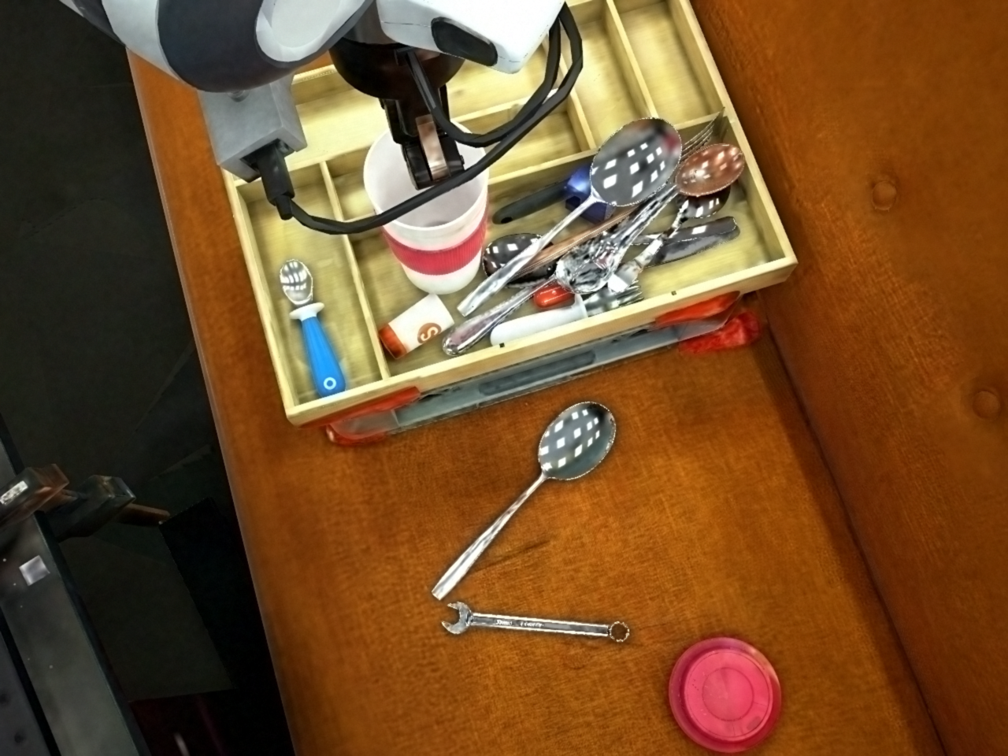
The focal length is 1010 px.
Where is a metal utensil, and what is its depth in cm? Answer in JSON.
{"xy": [624, 172], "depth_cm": 85.2}
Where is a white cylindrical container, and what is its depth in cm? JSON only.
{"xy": [421, 314], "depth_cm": 84.5}
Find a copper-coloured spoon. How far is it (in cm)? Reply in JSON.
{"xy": [696, 176], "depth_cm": 88.4}
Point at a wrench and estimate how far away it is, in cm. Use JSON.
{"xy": [489, 620], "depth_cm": 91.8}
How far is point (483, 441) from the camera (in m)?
0.967
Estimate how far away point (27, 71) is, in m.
1.613
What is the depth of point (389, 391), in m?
0.836
